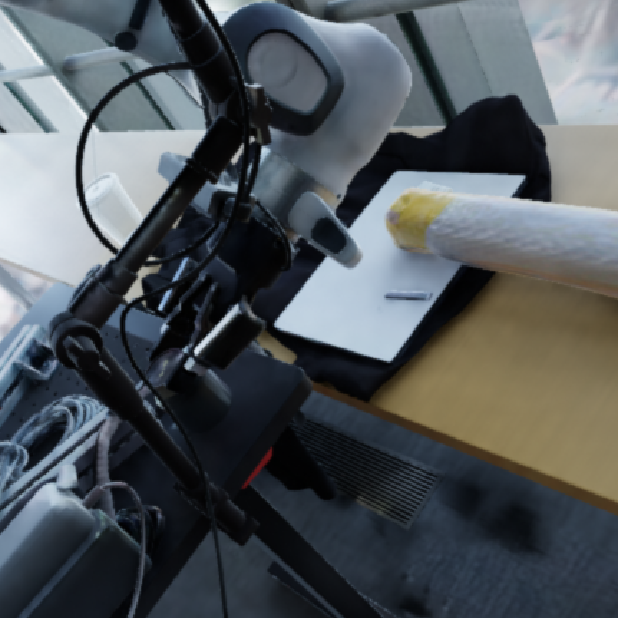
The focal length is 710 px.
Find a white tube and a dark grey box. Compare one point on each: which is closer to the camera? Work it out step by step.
White tube: pixel (491, 228), depth ≈ 74.4 cm
Dark grey box: pixel (68, 559), depth ≈ 59.1 cm
Compare the depths: 59.1 < 74.4
Closer to the camera: dark grey box
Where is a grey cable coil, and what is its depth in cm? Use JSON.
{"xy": [16, 449], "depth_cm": 80.7}
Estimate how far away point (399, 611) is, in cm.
139.2
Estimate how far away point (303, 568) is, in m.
1.14
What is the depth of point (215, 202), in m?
0.54
